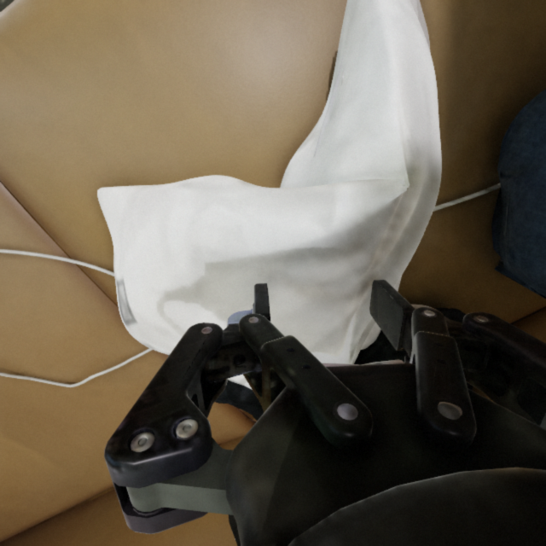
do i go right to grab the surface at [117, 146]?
no
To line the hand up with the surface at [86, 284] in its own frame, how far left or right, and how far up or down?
21.1 centimeters to the left and 4.7 centimeters down
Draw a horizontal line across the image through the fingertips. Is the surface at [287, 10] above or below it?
above
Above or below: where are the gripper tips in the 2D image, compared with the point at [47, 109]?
below
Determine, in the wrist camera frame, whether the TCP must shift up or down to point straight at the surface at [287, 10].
up
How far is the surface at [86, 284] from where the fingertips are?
24.9 centimeters
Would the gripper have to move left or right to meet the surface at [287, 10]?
left
